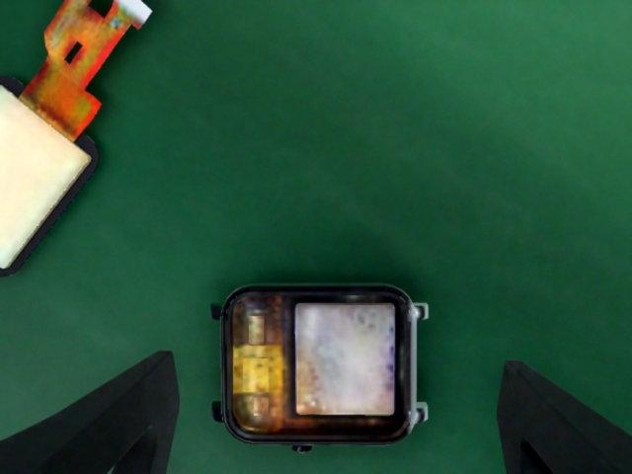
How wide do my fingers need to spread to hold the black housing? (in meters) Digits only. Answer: 0.045
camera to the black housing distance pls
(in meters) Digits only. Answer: 0.139
